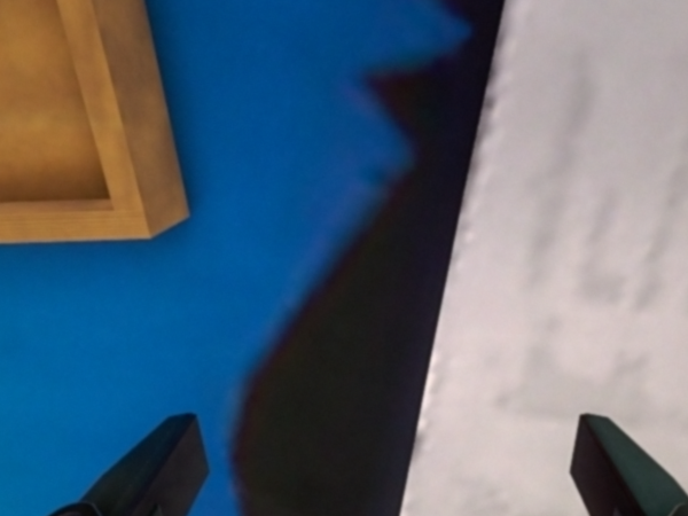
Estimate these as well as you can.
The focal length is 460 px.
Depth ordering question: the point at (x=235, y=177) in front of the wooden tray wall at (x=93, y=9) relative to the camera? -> no
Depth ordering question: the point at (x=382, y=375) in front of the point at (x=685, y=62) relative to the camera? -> no
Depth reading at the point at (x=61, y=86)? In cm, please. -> 14.1
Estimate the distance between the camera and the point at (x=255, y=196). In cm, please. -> 15.3
